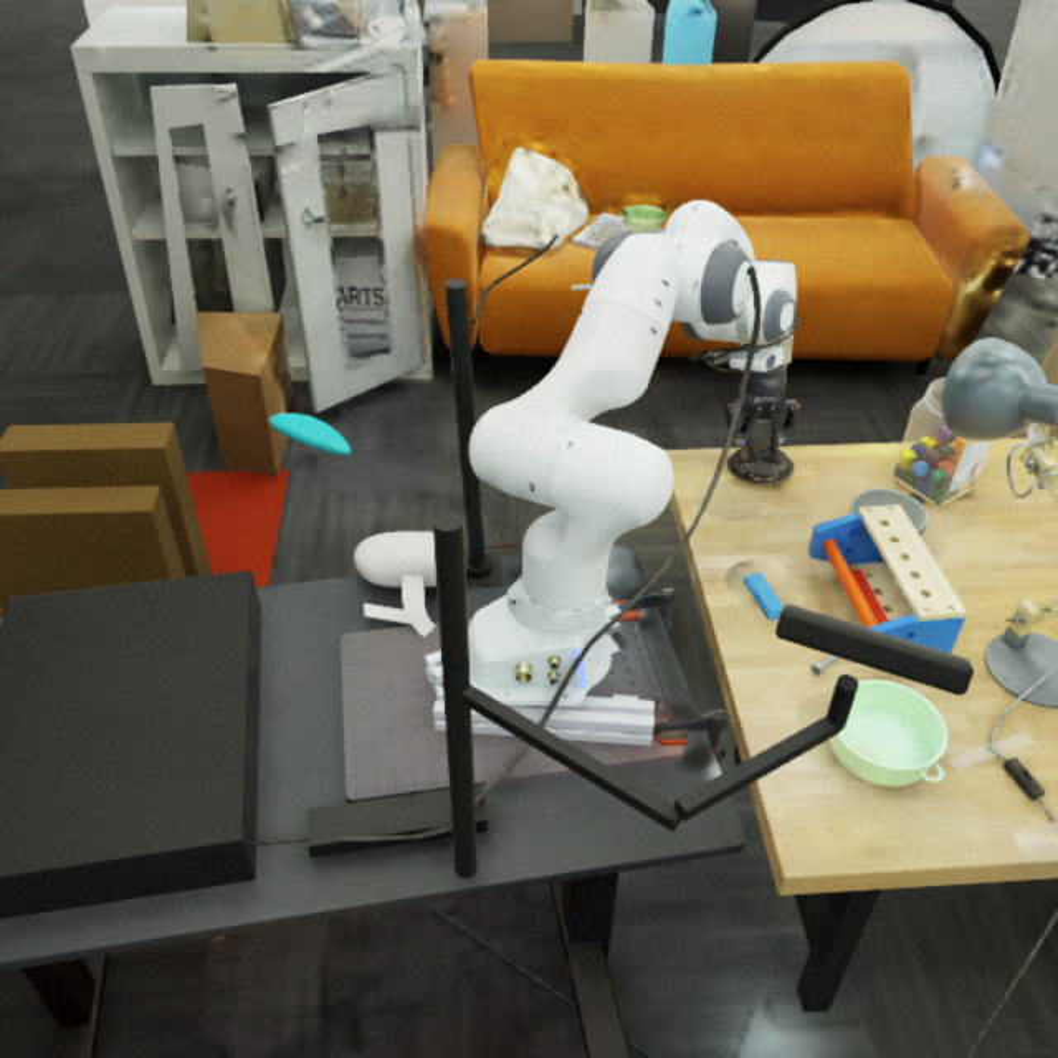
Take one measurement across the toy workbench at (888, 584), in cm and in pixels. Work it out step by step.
Physical span ≈ 14.0 cm
Edges: (854, 606), (933, 557)
Apparent span = √((933 - 854)² + (606 - 557)²) = 93 px
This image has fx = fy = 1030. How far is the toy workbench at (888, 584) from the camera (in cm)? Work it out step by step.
Distance from the camera = focal length · physical span / apparent span = 1030 · 14.0 / 93 = 155.1 cm
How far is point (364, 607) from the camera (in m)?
1.599
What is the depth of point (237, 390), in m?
2.951
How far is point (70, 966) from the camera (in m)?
1.745
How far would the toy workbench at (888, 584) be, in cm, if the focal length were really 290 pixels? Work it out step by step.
Distance from the camera = focal length · physical span / apparent span = 290 · 14.0 / 93 = 43.7 cm
